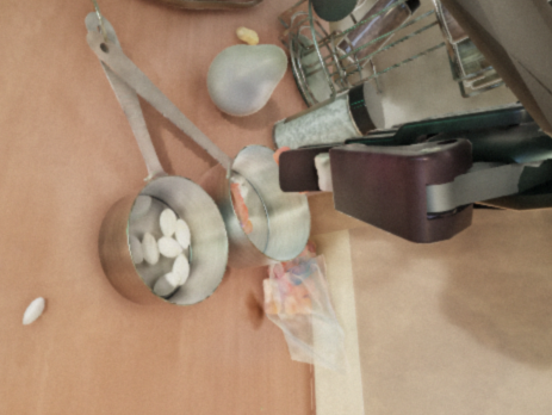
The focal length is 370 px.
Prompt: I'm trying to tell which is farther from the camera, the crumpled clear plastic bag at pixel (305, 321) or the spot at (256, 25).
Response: The spot at (256, 25).

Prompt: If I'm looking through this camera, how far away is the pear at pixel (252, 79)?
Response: Approx. 26.2 centimeters.

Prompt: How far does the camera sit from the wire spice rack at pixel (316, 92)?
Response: Approx. 45.0 centimeters.

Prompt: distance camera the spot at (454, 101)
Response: Approx. 45.5 centimeters.

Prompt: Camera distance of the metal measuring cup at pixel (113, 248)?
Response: Approx. 17.2 centimeters.

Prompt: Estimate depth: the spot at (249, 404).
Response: Approx. 25.4 centimeters.

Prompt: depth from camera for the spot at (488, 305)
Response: Approx. 27.9 centimeters.

